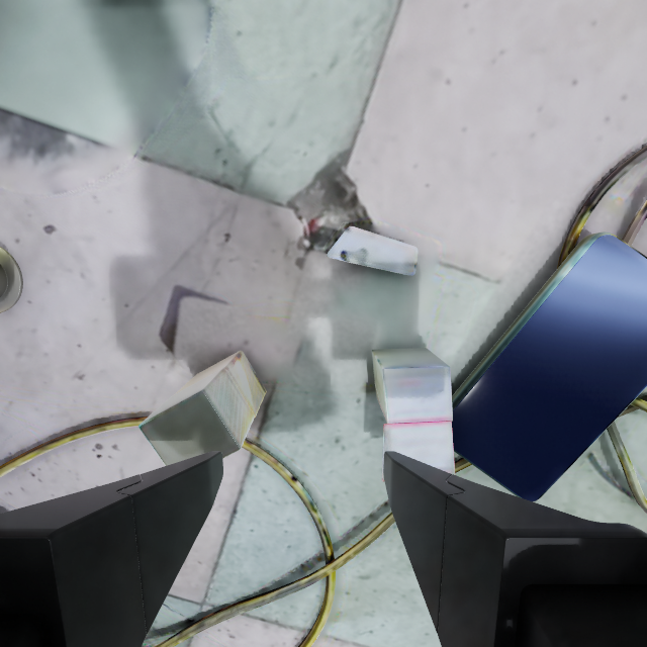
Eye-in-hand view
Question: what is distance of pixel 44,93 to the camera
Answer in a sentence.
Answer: It's roughly 8.0 inches from the lens.

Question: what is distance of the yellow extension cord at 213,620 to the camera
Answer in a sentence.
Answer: It's roughly 10.1 inches from the lens.

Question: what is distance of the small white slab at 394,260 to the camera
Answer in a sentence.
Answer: It's roughly 8.0 inches from the lens.

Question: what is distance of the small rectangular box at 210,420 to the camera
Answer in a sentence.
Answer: It's roughly 6.3 inches from the lens.

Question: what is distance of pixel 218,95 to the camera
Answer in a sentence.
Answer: It's roughly 8.0 inches from the lens.

